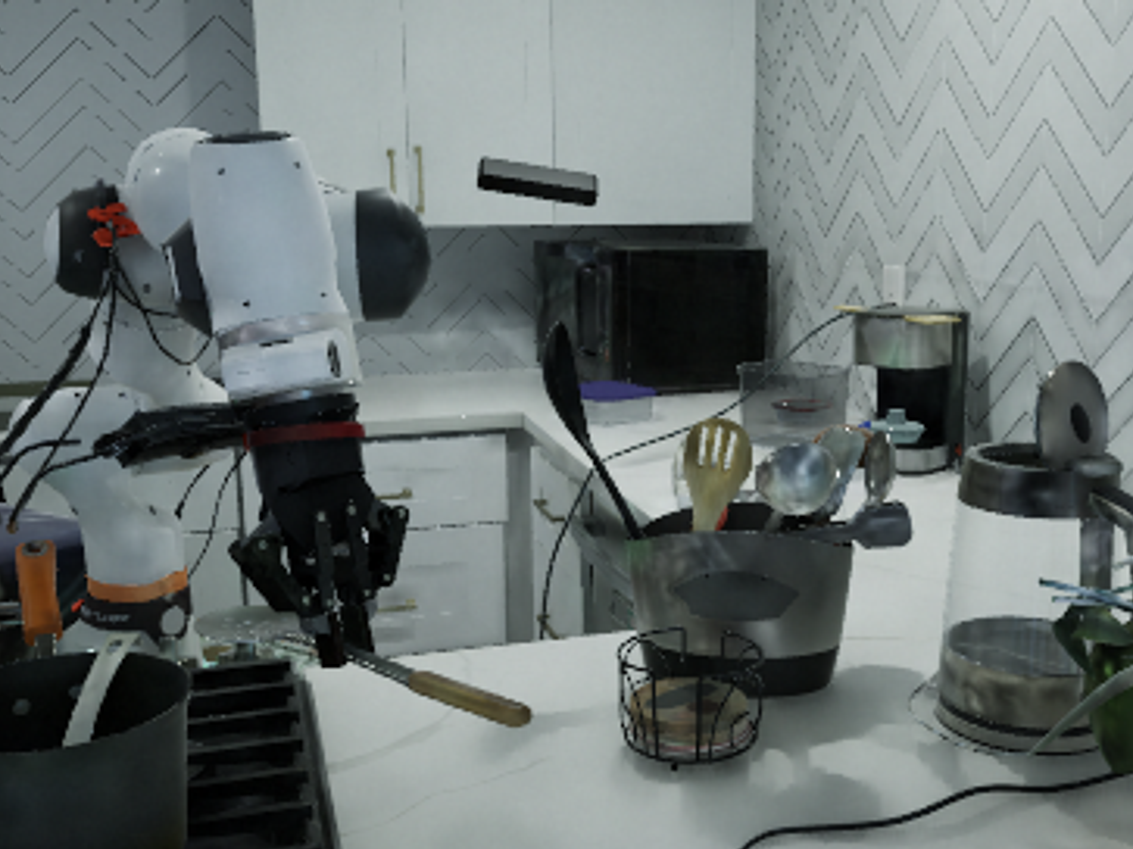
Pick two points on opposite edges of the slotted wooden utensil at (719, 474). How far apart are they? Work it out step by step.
Real span ≈ 5.7 cm
Edges: (683, 474), (749, 474)
Span in the image = 749 - 683 = 66 px
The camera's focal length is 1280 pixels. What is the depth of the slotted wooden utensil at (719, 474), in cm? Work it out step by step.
Depth = focal length × real span / span in the image = 1280 × 5.7 / 66 = 110.5 cm
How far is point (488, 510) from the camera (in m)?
2.688
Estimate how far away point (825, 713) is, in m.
1.141
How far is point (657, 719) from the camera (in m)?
1.025
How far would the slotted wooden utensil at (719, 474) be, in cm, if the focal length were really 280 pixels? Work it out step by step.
Depth = focal length × real span / span in the image = 280 × 5.7 / 66 = 24.2 cm
